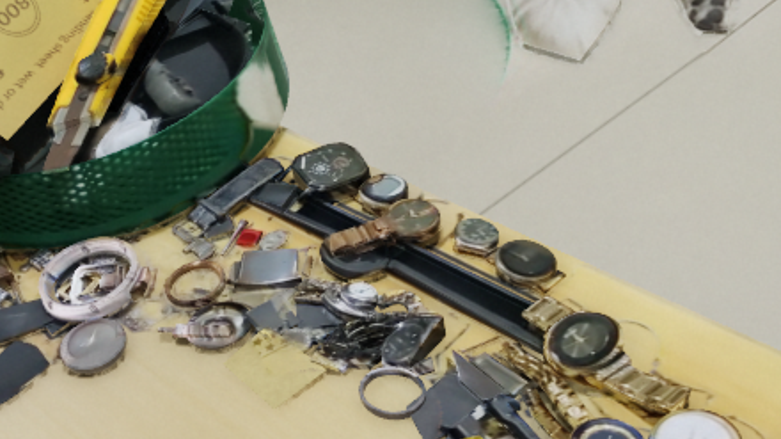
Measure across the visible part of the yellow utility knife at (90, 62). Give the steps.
True span: about 3.5 cm
Endpoints: (74, 54), (121, 79)
Apparent span = sqrt((121 - 74)^2 + (79 - 54)^2) = 53 px
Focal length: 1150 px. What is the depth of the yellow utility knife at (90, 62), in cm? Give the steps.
Distance from the camera = focal length * true span / apparent span = 1150 * 3.5 / 53 = 75.9 cm
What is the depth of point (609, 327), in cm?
56.5
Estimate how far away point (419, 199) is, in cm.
66.8
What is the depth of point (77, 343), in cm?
65.4
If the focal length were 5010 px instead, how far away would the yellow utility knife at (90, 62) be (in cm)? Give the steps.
Distance from the camera = focal length * true span / apparent span = 5010 * 3.5 / 53 = 330.8 cm
